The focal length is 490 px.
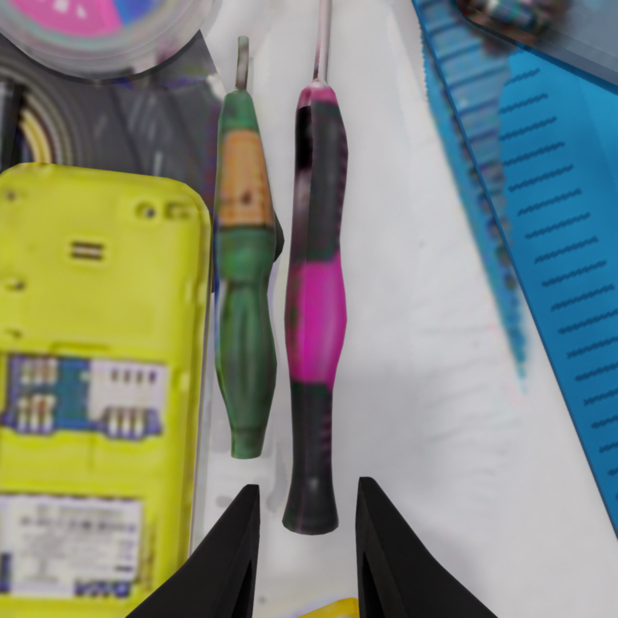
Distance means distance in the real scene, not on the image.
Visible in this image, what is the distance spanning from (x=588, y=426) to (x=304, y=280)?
3.02 inches

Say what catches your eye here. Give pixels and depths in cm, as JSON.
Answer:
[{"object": "black magenta screwdriver", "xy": [307, 293], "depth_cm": 10.6}, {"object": "green screwdriver", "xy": [240, 298], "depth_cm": 10.5}]

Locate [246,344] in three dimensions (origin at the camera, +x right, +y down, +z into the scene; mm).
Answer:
(-13, 8, 104)

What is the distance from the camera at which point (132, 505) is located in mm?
106

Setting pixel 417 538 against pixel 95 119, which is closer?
pixel 417 538

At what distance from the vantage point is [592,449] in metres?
0.117

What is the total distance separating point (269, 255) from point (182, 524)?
6.2 centimetres

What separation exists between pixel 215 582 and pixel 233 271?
0.191ft

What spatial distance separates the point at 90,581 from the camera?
0.105 meters

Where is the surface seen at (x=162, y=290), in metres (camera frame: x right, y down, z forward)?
(-0.032, -0.004, 0.105)

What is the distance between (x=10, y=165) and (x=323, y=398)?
0.092 metres

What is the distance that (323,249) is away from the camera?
4.23 inches

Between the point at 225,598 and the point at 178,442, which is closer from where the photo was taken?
the point at 225,598

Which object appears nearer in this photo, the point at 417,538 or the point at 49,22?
the point at 417,538

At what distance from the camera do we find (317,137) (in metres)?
0.107

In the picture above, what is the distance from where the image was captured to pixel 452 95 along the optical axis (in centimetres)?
11.6

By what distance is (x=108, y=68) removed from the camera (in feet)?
0.367

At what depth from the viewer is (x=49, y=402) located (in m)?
0.104
